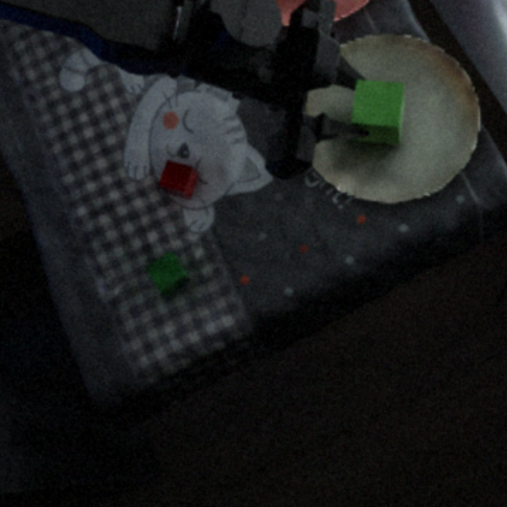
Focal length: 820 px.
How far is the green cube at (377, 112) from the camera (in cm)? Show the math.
Physical size ≈ 6.8 cm
Endpoints: (375, 142), (380, 81)
Size in pixels = sqrt((380 - 375)^2 + (142 - 81)^2) = 61 px
Distance = focal length * physical size / size in pixels = 820 * 6.8 / 61 = 91.4 cm
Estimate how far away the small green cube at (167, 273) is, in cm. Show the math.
Physical size ≈ 3.8 cm
Endpoints: (158, 259), (177, 288)
Size in pixels = sqrt((177 - 158)^2 + (288 - 259)^2) = 35 px
Distance = focal length * physical size / size in pixels = 820 * 3.8 / 35 = 89.0 cm
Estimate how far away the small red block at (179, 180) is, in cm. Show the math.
Physical size ≈ 3.8 cm
Endpoints: (161, 174), (195, 185)
Size in pixels = sqrt((195 - 161)^2 + (185 - 174)^2) = 36 px
Distance = focal length * physical size / size in pixels = 820 * 3.8 / 36 = 86.6 cm
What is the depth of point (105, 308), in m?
0.861
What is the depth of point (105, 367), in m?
0.842
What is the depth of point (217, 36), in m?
0.710
